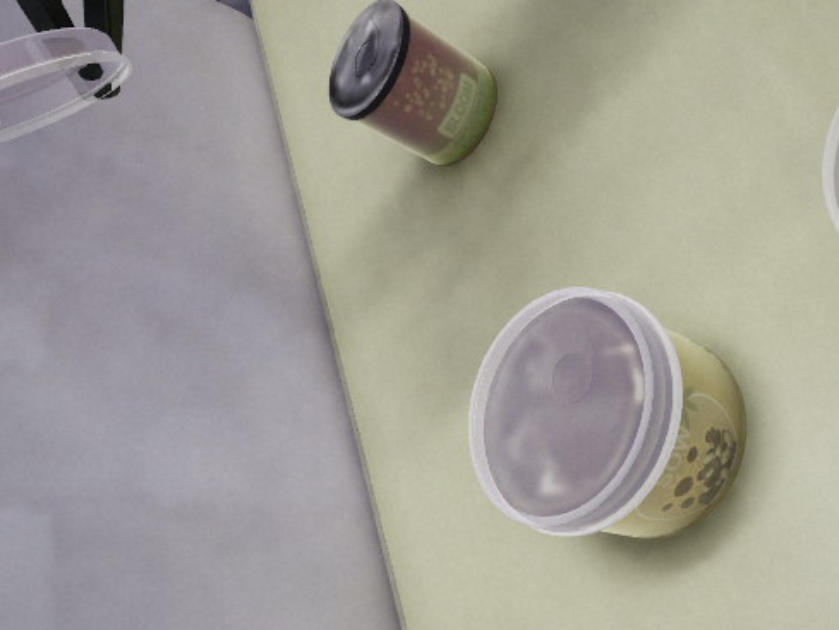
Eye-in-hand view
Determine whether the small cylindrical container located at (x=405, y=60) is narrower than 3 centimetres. no
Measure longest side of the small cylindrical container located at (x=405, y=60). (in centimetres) It measures roughly 8.3 centimetres.
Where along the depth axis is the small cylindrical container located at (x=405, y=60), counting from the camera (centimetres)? Roughly 38.2 centimetres from the viewpoint.
